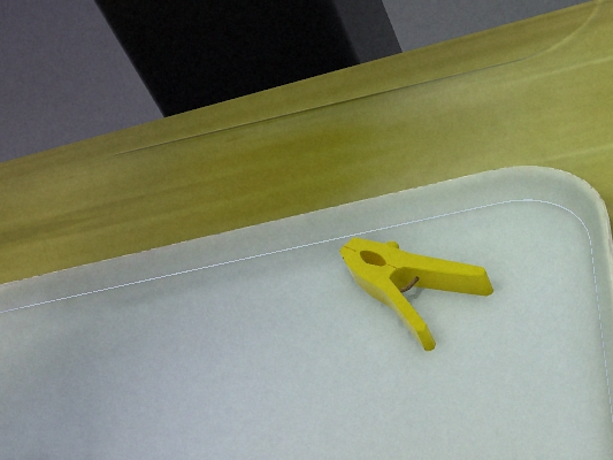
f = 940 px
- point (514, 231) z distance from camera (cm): 32.4
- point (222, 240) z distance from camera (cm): 37.3
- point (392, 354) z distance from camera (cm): 30.4
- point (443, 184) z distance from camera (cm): 34.0
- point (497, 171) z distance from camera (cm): 33.3
